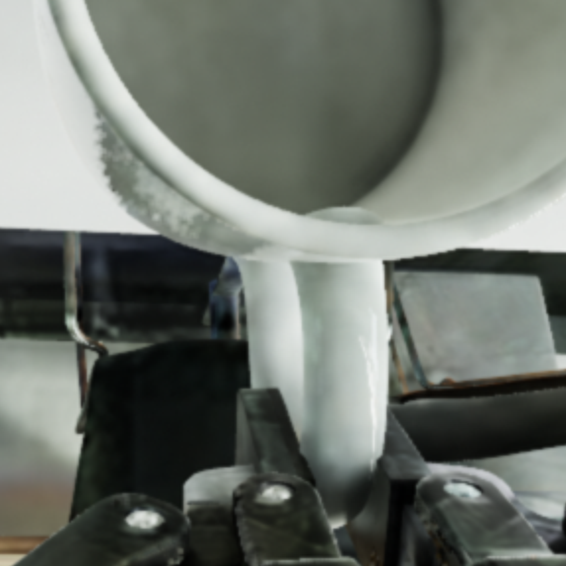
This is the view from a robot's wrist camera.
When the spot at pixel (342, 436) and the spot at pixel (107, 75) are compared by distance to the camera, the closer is the spot at pixel (107, 75).
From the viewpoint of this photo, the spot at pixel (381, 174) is 221 millimeters away.
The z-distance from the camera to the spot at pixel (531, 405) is 1798 millimeters.
